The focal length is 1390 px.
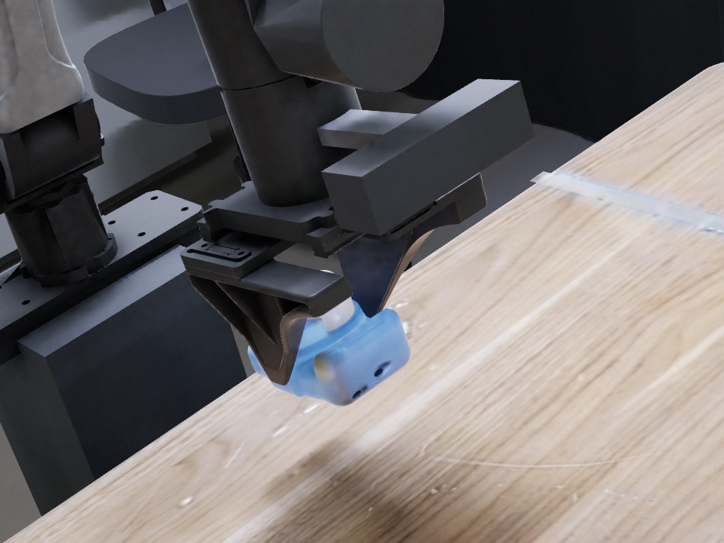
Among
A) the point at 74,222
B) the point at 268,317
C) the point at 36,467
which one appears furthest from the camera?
the point at 36,467

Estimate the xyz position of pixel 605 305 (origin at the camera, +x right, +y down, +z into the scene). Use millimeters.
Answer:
(144, 20, 820)

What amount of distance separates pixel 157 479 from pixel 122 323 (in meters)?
0.21

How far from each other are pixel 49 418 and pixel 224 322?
0.14 meters

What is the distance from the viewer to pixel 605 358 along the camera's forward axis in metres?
0.77

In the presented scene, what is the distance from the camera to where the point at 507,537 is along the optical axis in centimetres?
66.7

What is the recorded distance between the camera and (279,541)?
702 mm

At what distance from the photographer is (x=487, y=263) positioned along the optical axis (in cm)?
89.1

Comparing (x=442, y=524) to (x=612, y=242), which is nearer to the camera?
(x=442, y=524)

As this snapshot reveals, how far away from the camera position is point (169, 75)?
247.7 cm

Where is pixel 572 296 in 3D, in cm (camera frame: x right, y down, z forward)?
(12.7, 1.5, 83.7)

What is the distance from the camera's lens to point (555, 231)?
90.7 cm

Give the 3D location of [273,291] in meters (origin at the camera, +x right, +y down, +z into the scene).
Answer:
(-0.038, 0.009, 0.593)

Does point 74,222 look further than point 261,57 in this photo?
Yes

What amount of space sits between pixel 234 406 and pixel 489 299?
170mm

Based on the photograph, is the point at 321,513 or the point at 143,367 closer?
the point at 321,513

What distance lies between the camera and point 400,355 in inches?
26.74

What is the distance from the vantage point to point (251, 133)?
59.7 cm

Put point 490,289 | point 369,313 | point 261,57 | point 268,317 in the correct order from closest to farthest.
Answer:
point 261,57 → point 268,317 → point 369,313 → point 490,289

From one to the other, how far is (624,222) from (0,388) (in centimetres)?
47.0

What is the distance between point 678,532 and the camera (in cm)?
64.4

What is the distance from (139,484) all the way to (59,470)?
27.1cm

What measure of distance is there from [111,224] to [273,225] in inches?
18.11
